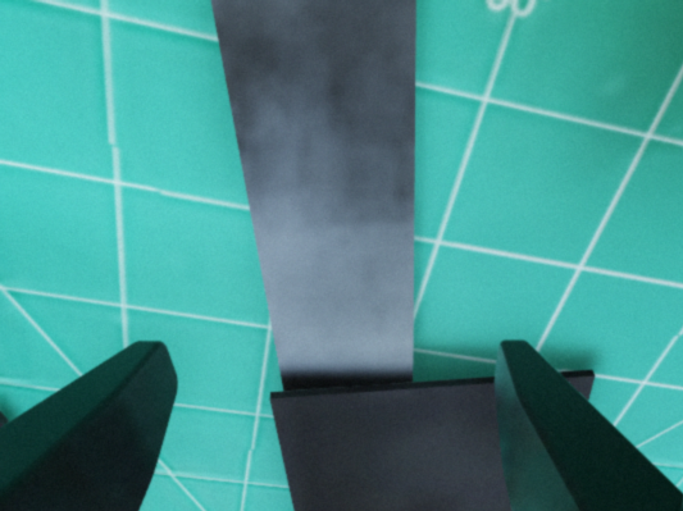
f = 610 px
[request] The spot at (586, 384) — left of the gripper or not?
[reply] Nope.
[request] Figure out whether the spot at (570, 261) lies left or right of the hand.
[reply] right
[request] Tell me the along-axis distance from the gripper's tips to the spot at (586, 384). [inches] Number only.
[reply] 0.5
